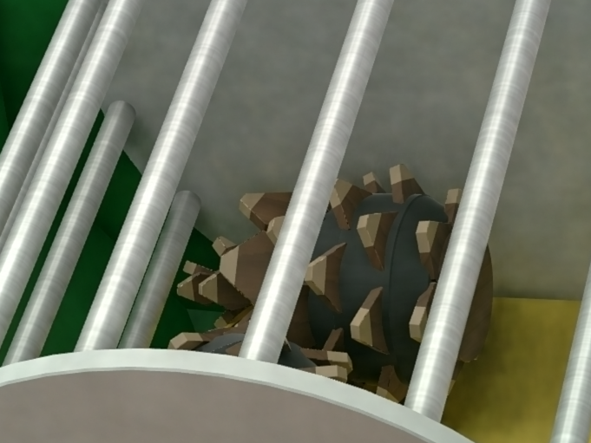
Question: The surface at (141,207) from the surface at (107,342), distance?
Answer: It comes to 1.0 in.

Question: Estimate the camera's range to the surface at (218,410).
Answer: It's about 16.0 in away.

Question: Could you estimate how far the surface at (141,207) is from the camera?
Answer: Its depth is about 17.1 in.

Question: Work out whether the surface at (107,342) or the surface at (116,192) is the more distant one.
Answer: I think the surface at (116,192).

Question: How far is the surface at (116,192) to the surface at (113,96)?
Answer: 1.1 in

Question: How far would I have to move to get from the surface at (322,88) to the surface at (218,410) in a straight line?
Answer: Straight line: 6.1 in.

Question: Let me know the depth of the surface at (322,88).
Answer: I'd say 21.8 in.

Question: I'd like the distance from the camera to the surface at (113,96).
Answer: Roughly 22.3 in from the viewpoint.

